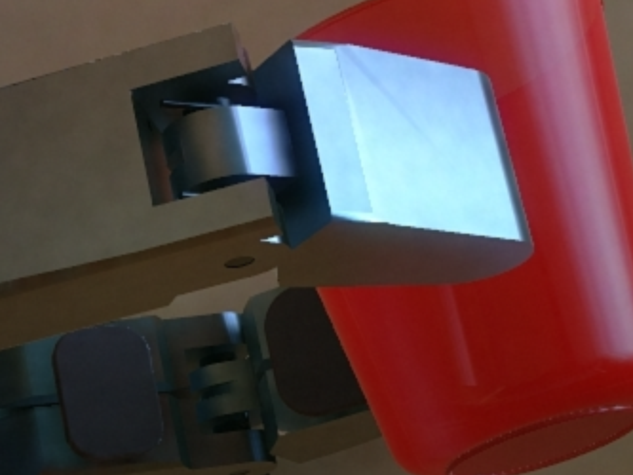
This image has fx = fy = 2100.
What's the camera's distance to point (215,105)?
~34.5 centimetres
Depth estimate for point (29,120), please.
~33.8 centimetres
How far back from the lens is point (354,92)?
~35.0 centimetres
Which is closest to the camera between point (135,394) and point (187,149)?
point (187,149)
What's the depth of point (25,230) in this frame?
~33.3 centimetres
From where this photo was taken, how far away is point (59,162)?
~33.5 centimetres
